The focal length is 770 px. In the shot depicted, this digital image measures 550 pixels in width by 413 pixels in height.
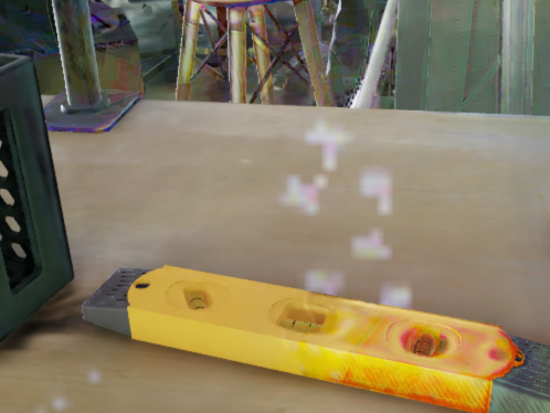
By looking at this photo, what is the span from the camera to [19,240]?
1.458ft

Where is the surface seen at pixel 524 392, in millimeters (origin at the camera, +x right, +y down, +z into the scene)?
(107, 80, 330)

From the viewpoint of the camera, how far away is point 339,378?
361 millimetres

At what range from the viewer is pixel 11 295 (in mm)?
398

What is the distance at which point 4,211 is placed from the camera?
438 mm

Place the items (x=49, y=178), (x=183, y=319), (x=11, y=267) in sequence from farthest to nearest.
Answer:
(x=11, y=267) > (x=49, y=178) > (x=183, y=319)

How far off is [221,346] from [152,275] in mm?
61

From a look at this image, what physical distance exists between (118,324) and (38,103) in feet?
0.393

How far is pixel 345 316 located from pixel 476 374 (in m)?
0.070

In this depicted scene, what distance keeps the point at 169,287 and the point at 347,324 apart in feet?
0.317

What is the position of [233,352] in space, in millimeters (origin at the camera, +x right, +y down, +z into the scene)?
(-20, 71, 378)

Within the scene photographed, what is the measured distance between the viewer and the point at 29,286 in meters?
0.410

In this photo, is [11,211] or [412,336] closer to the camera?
[412,336]

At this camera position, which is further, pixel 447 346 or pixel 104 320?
pixel 104 320

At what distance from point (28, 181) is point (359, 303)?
0.179 metres

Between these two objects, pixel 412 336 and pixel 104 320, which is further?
pixel 104 320

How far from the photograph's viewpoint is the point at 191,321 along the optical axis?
0.378m

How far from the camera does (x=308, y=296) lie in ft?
1.284

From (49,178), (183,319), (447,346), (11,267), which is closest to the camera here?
(447,346)

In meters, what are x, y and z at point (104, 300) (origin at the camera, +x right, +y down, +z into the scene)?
(-0.088, 0.049, 0.400)

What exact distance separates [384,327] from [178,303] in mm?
105

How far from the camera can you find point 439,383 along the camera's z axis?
0.342 meters

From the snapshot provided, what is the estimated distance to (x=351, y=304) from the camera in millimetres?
384
